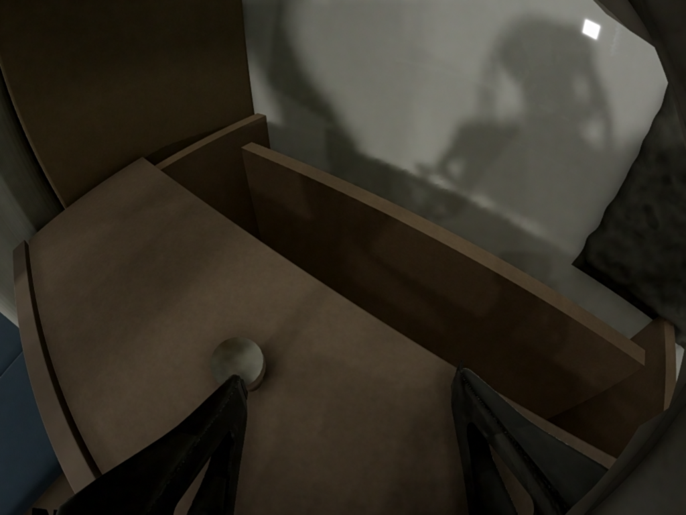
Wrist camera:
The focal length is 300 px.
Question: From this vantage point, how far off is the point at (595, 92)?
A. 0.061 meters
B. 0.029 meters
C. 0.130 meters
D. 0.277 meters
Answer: C

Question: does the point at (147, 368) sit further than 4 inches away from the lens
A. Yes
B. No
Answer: A

